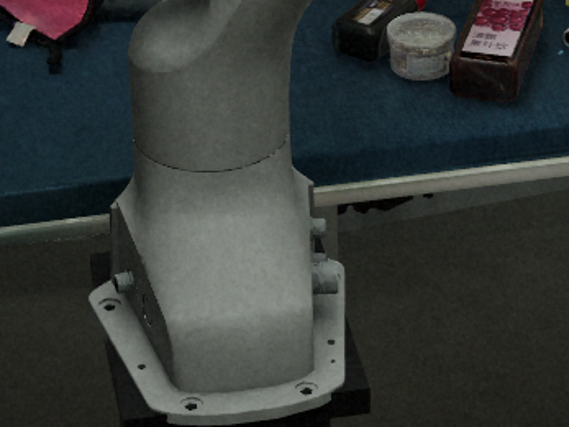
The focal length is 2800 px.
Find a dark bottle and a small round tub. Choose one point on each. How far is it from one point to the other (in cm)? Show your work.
Dark bottle: pixel (514, 13), depth ≈ 234.3 cm
Small round tub: pixel (427, 64), depth ≈ 231.4 cm
Offset across the image ≈ 8.4 cm
Depth offset = 234.3 - 231.4 = 2.9 cm
Distance = √(offset across the image² + depth offset²) = √(8.4² + 2.9²) = 8.9 cm
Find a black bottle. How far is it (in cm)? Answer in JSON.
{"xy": [355, 32], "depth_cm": 233.7}
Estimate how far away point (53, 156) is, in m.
2.222
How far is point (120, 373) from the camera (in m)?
1.943
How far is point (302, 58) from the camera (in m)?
2.358
